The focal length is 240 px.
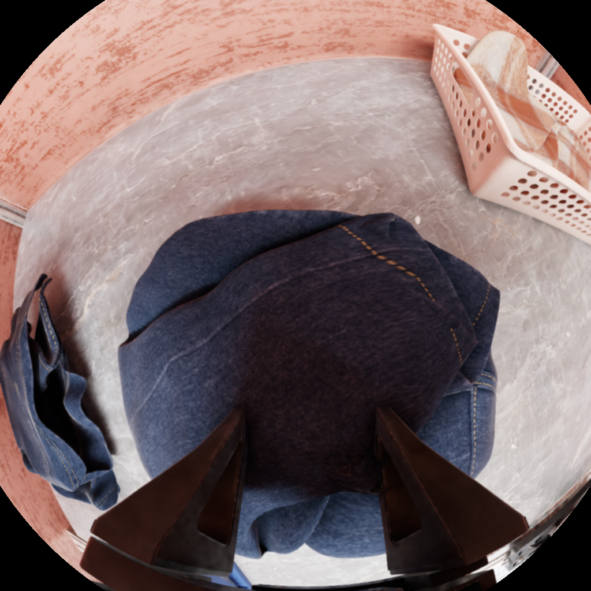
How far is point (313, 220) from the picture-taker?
0.361 ft

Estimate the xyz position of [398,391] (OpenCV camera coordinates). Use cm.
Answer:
(4.3, 4.0, 8.9)

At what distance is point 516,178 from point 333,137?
0.172 m

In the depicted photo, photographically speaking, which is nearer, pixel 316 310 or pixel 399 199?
pixel 316 310

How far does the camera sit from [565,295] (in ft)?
0.491

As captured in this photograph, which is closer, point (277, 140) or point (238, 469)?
point (238, 469)

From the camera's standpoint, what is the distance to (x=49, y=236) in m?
0.235

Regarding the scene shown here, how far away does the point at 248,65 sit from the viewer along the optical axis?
237mm

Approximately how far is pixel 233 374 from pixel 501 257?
239mm

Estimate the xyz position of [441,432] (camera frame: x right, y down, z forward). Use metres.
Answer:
(0.080, 0.075, 0.101)

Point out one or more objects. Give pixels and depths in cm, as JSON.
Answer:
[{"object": "dark blue denim garment", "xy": [38, 386], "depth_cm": 14.6}, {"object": "pink plastic basket", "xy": [491, 171], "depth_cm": 13.3}]

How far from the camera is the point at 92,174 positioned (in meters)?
0.239

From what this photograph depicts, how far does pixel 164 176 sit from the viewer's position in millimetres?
214

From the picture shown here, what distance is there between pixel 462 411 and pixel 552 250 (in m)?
0.231

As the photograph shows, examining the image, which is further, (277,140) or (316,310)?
(277,140)

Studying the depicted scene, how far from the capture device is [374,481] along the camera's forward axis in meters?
0.072

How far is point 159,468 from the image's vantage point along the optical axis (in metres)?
0.112

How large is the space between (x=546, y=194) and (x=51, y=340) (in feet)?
1.652
